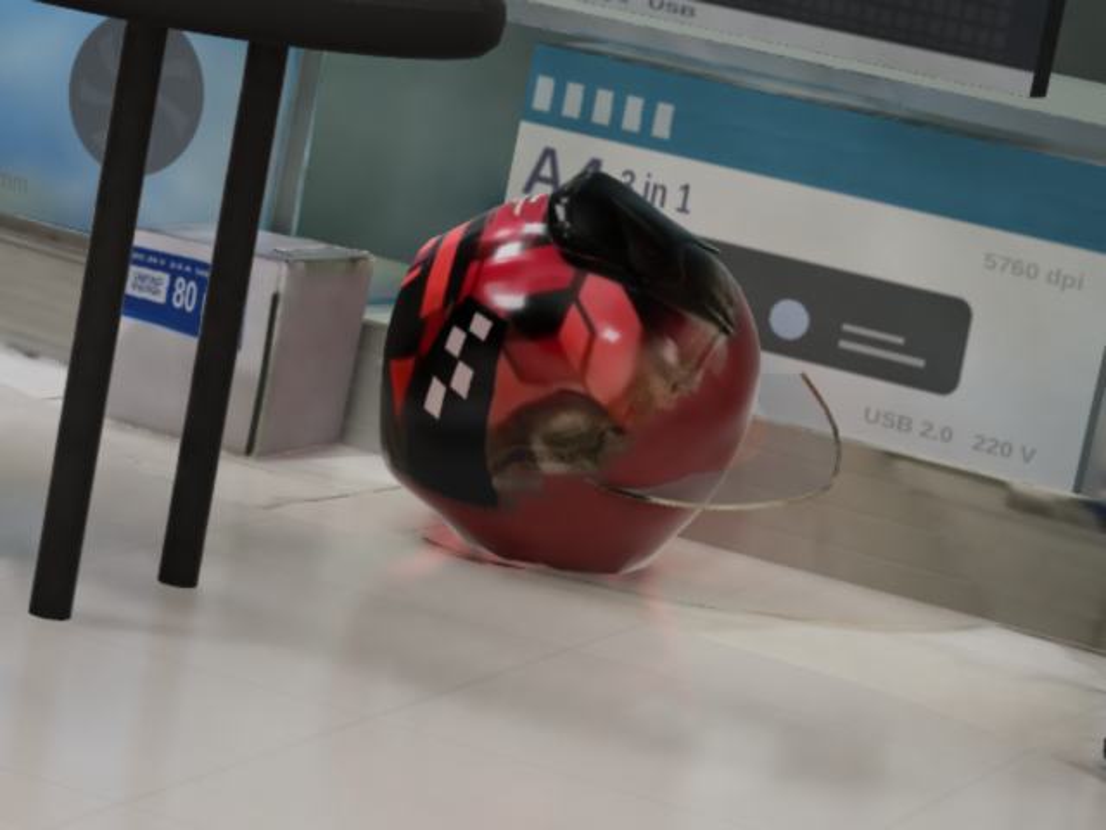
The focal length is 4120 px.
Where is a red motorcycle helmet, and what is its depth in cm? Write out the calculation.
Location: (495, 412)
Opposite edges: (384, 463), (751, 312)
Span in pixels = √((751 - 384)² + (463 - 312)²) = 397 px
Actual span ≈ 27.6 cm
Depth = focal length × actual span / span in pixels = 4120 × 27.6 / 397 = 286.4 cm
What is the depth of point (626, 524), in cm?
283.5
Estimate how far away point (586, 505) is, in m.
2.818
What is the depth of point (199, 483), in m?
2.583
